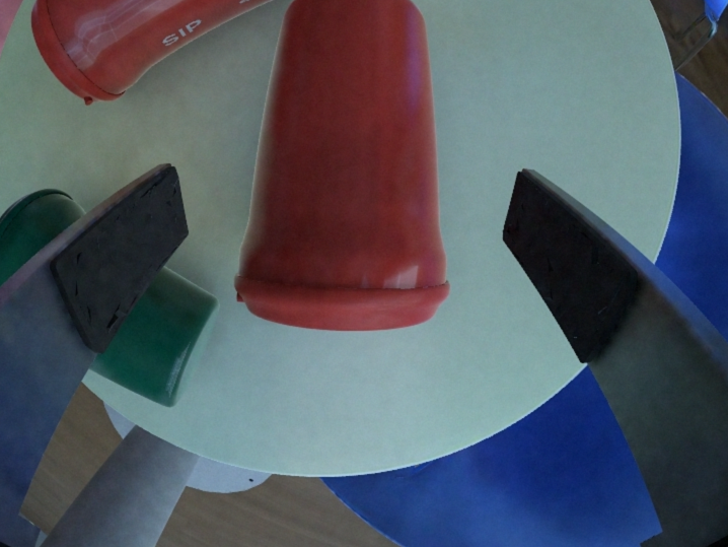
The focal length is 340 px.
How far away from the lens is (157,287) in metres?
0.142

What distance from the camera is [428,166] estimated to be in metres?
0.116

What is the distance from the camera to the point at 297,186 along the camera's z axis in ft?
0.339

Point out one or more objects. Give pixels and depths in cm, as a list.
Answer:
- red tumbler [359, 168]: 10.2 cm
- blue chair [676, 67]: 57.4 cm

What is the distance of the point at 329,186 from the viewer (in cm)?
10.1

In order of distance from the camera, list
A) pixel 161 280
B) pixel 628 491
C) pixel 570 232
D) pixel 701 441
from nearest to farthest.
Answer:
pixel 701 441
pixel 570 232
pixel 161 280
pixel 628 491

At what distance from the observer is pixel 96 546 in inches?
10.14

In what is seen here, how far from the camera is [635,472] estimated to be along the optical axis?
26.9 centimetres

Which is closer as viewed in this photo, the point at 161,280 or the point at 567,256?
the point at 567,256

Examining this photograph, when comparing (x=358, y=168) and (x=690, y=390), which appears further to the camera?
(x=358, y=168)

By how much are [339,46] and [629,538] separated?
0.497 metres

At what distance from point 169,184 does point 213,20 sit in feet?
0.374

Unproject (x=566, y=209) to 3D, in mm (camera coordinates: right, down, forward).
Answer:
(44, -14, 65)

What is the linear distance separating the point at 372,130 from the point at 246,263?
0.200 ft

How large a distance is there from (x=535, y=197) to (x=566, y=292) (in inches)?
1.04

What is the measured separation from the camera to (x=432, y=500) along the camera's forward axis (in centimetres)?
31.9

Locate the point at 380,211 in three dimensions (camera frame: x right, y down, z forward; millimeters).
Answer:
(5, -19, 104)

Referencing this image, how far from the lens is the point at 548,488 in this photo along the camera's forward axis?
0.319 meters
